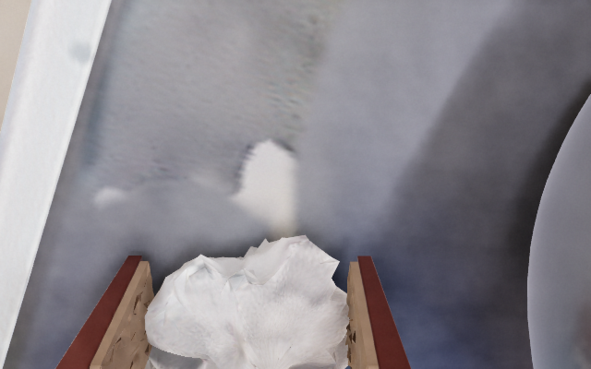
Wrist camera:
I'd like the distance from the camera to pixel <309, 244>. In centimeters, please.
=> 13.4
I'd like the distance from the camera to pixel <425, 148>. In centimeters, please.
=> 14.4
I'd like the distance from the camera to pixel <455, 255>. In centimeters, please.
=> 16.9
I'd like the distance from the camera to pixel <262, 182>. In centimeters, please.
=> 14.1
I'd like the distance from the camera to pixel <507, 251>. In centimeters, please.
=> 17.1
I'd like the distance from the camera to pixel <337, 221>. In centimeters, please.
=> 15.3
